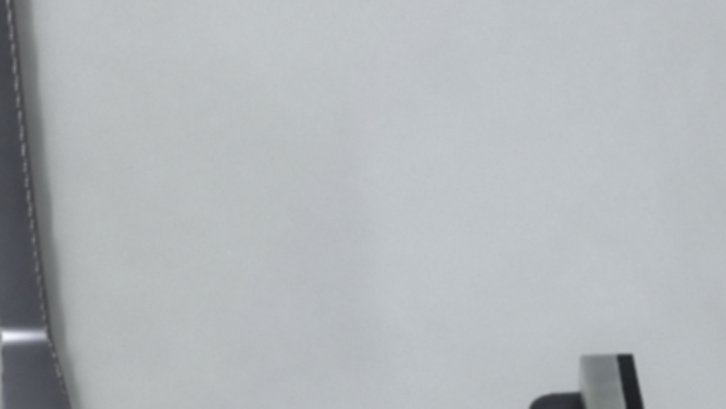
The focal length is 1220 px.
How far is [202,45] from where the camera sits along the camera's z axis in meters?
0.24

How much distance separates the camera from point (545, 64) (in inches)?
9.24

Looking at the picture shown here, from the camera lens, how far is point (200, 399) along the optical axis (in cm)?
25.9

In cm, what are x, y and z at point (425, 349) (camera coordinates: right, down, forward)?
(1.3, 3.0, 25.2)

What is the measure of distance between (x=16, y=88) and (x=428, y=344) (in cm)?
9.3

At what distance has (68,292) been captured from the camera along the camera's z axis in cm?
25.6

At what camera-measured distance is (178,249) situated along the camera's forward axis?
0.825 feet

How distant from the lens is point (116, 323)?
25.7 cm

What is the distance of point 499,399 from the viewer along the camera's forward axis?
253 millimetres

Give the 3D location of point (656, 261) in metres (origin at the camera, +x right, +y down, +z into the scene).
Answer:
(0.059, 0.012, 0.242)

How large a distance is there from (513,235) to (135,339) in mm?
80

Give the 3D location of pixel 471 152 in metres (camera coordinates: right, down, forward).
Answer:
(0.022, -0.010, 0.241)

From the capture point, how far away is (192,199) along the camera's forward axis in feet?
0.81

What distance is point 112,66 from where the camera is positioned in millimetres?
243
